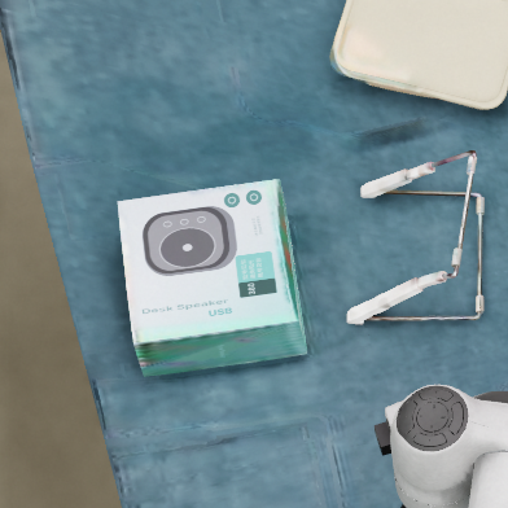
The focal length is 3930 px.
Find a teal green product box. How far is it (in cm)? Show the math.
Pixel: (245, 289)
Endpoints: (197, 190), (222, 366)
Apparent span = √((222 − 197)² + (366 − 190)²) = 178 px
Physical span ≈ 18.9 cm
Depth = focal length × physical span / apparent span = 3930 × 18.9 / 178 = 417.3 cm
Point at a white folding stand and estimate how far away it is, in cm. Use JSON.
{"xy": [412, 288], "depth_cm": 416.4}
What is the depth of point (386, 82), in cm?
427.7
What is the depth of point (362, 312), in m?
4.207
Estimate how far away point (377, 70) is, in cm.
428.7
